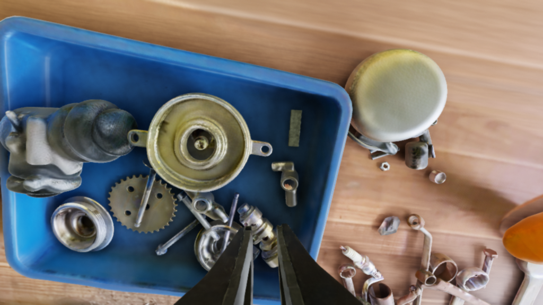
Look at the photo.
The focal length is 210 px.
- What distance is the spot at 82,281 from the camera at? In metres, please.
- Somewhere near 0.16 metres.
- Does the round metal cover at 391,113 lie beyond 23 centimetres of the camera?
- No
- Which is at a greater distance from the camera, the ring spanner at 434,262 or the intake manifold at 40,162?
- Farther: the ring spanner
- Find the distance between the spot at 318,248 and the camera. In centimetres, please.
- Maybe 17 centimetres.
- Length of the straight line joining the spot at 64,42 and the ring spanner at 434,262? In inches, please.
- Around 14 inches, point to point.
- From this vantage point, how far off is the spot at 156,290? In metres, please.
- It's roughly 0.17 metres from the lens.
